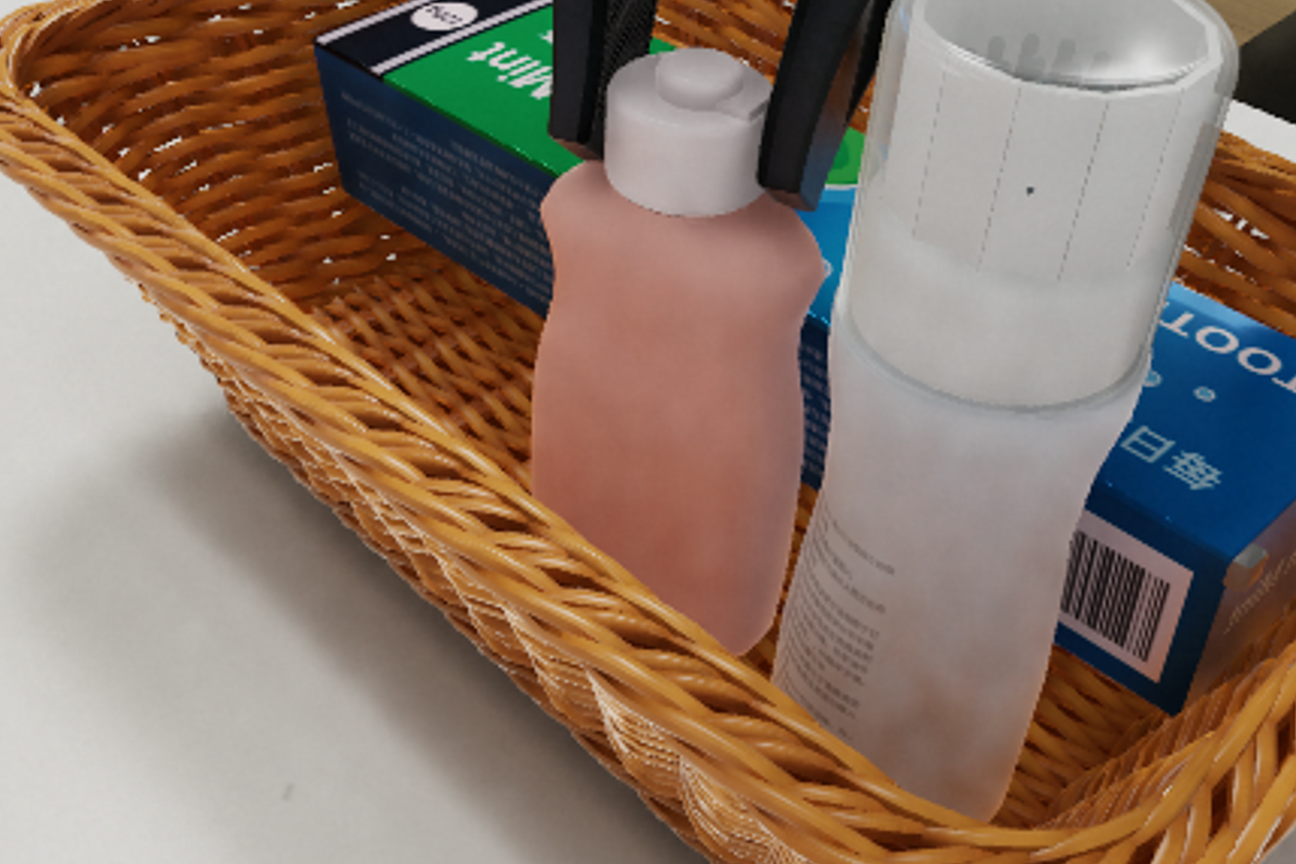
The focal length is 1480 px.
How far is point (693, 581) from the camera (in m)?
0.265
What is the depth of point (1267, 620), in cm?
26.2
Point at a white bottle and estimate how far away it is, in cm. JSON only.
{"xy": [980, 539], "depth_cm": 20.6}
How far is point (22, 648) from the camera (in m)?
0.304
